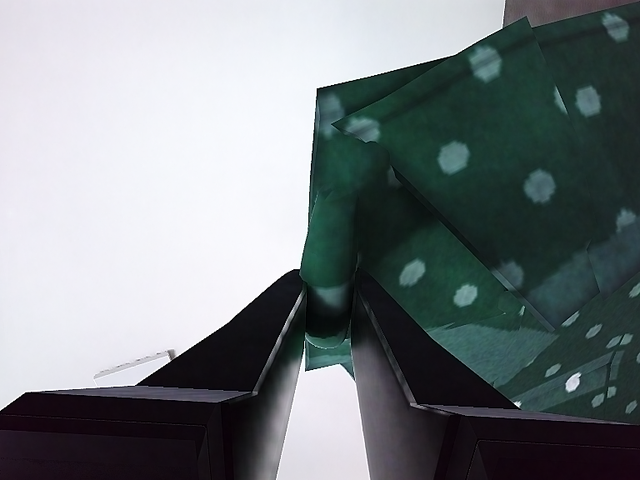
- ok so pixel (231, 240) and pixel (575, 317), which one is further away from the camera in this shot
- pixel (231, 240)
- Next, the distance between pixel (294, 84) and pixel (231, 240). Report lengths in inches. A rough figure will do.
- 7 in
- What is the depth value of pixel (207, 161) (inches)? A rough figure will do.
- 20 in
- Tell me the distance between the camera and pixel (443, 12). Report lengths in inches. A rough figure will do.
- 21 in
- Please tell me the depth of pixel (294, 84) as seen from the camera. Report lengths in inches. A rough figure will do.
- 20 in
- What's the distance between pixel (211, 327) and pixel (303, 193) (inches)? A rough figure will do.
- 8 in
- What is the depth value of pixel (211, 327) (inches)? A rough figure will do.
- 24 in
